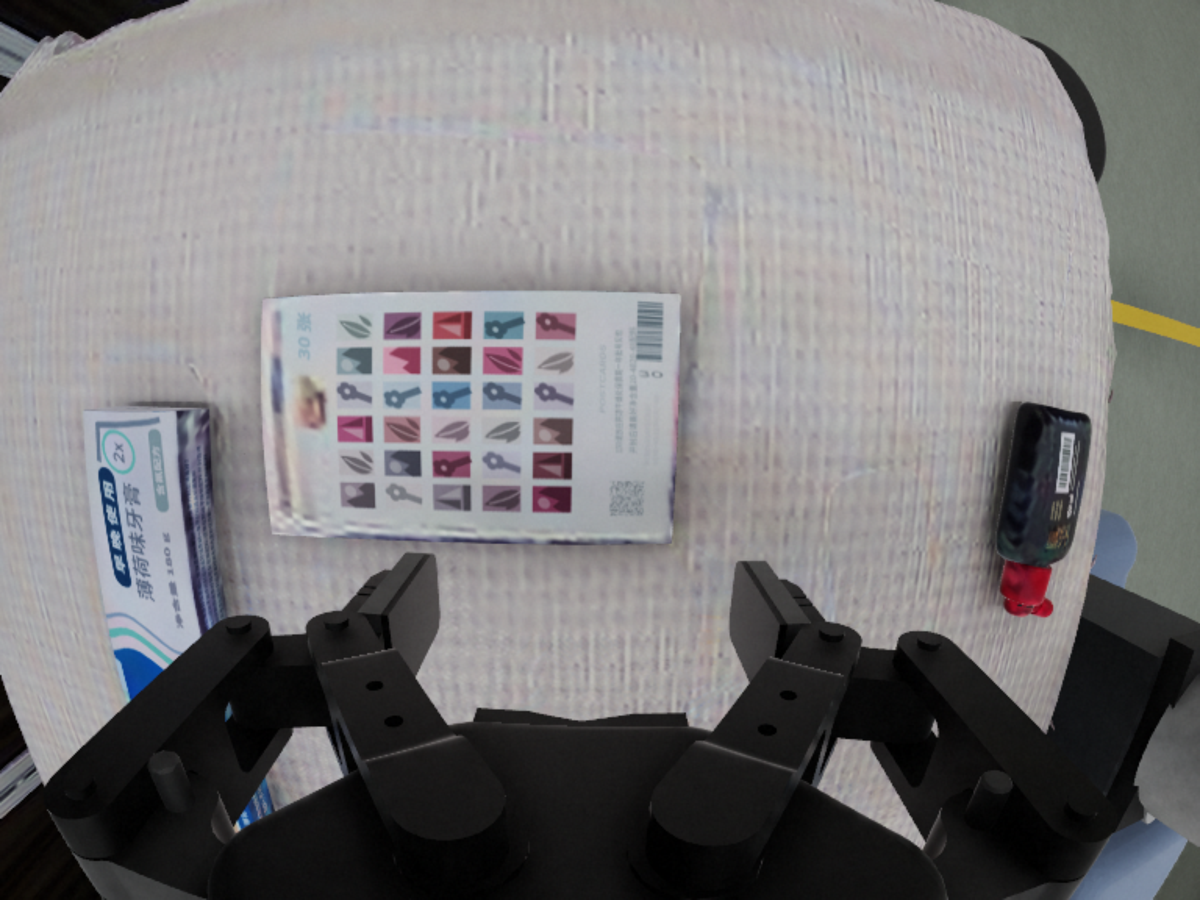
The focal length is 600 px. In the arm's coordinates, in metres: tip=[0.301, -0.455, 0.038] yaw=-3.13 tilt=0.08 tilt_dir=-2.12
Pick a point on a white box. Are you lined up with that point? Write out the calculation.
White box: at (592, 452)
Where the gripper would land: (578, 513)
Gap right in the image ≈ 0.004 m
Gap up in the image ≈ 0.024 m
Image right, in the arm's axes = (cos(yaw), sin(yaw)) = (cos(-3.13), sin(-3.13)) = (-1.000, -0.012)
Image up, in the arm's axes = (-sin(yaw), cos(yaw)) = (0.012, -1.000)
Move = gap right · image right + gap up · image up = 0.004 · (-1.000, -0.012) + 0.024 · (0.012, -1.000) = (-0.004, -0.024) m
Target = tip + move = (0.301, -0.455) + (-0.004, -0.024) = (0.297, -0.479) m
Length of the move = √((-0.004)² + (-0.024)²) = 0.024 m
Lined up (within 0.02 m)? 0.024 ≥ 0.02, so no
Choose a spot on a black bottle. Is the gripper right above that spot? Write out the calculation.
Black bottle: at (1041, 510)
Where the gripper would land: (578, 513)
Gap right in the image ≈ 0.218 m
Gap up in the image ≈ 0.002 m
Image right, in the arm's axes = (cos(yaw), sin(yaw)) = (cos(-3.13), sin(-3.13)) = (-1.000, -0.012)
Image up, in the arm's axes = (-sin(yaw), cos(yaw)) = (0.012, -1.000)
Move = gap right · image right + gap up · image up = 0.218 · (-1.000, -0.012) + 0.002 · (0.012, -1.000) = (-0.218, -0.005) m
Target = tip + move = (0.301, -0.455) + (-0.218, -0.005) = (0.083, -0.460) m
Length of the move = √((-0.218)² + (-0.005)²) = 0.218 m
Lined up (within 0.02 m)? 0.218 ≥ 0.02, so no
